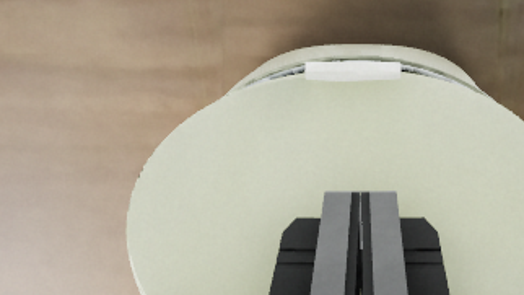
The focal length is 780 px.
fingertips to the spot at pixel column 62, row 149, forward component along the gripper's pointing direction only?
22.8 centimeters forward.

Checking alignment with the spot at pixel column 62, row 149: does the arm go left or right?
I'm going with left.

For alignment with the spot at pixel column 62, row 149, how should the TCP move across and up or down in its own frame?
It's 14.9 centimeters left and 8.7 centimeters down.

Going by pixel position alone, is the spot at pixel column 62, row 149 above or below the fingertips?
In the photo, the spot at pixel column 62, row 149 is above the fingertips.

